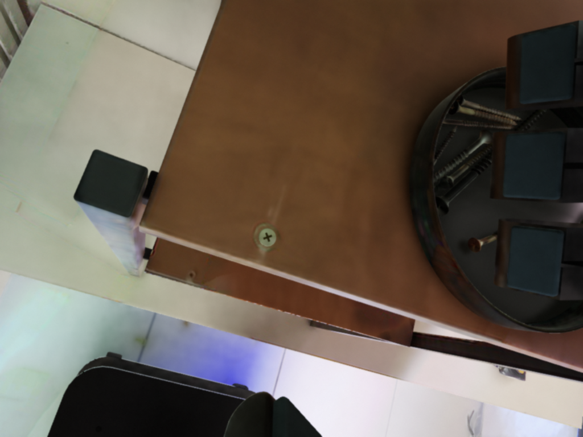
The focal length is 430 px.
Which object, the black screw seen at (462, 184) or the spot at (200, 301), has more distance to the camera?
the spot at (200, 301)
Which object, the spot at (56, 57) or the silver screw seen at (485, 139), has more distance to the camera?
the spot at (56, 57)
Which object, the spot at (543, 30) or the spot at (180, 105), has more distance to the camera?
the spot at (180, 105)
Which object, the spot at (25, 65) or the spot at (484, 293), has more distance to the camera?
the spot at (25, 65)
